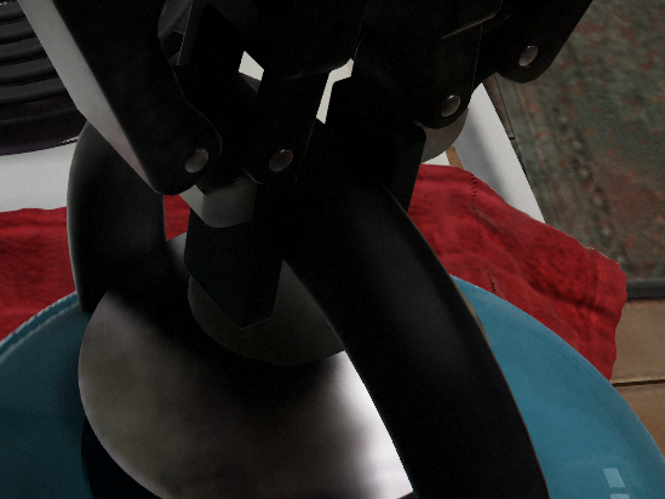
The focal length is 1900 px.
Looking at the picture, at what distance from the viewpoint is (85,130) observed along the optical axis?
1.343ft

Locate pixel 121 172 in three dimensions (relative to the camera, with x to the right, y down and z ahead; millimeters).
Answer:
(-47, -17, 419)

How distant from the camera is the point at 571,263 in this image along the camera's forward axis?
70.3cm

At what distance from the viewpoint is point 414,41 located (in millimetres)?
336

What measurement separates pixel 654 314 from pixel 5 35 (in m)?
1.297

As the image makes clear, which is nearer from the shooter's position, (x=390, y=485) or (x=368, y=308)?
(x=368, y=308)

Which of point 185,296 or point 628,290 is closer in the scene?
point 185,296

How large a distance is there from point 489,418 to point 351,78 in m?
0.069

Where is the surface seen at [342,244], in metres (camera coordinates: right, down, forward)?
(0.002, -0.001, 0.343)

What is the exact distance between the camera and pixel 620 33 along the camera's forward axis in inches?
88.72

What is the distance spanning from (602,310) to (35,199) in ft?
0.694

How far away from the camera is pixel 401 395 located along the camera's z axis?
336mm

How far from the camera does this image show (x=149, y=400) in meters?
0.410

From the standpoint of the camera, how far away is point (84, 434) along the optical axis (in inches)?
16.44

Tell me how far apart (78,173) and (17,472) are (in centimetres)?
6.7

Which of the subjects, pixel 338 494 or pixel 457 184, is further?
pixel 457 184

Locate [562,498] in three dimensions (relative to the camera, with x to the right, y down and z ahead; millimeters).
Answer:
(50, 54, 415)

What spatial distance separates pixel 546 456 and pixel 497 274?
25.4cm

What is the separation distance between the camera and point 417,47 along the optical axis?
0.336 m

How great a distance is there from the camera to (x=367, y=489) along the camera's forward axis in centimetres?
39.8

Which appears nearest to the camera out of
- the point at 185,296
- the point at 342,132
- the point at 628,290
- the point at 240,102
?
the point at 240,102

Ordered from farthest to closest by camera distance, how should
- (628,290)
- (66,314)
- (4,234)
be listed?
(628,290) → (4,234) → (66,314)

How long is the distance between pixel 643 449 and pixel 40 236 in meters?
0.278
